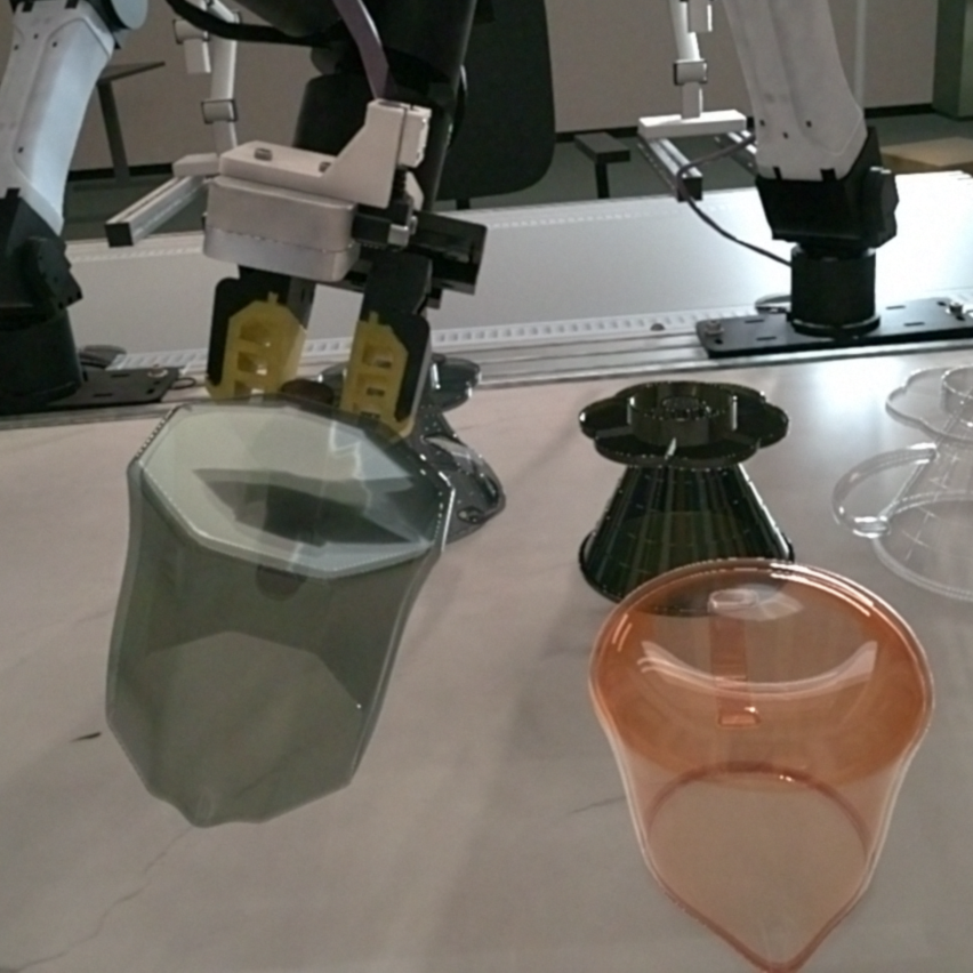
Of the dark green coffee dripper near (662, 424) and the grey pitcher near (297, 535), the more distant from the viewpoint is the dark green coffee dripper.
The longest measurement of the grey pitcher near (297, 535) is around fifteen centimetres.
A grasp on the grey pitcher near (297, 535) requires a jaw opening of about eight centimetres.
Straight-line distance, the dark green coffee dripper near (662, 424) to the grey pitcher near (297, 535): twenty-four centimetres.
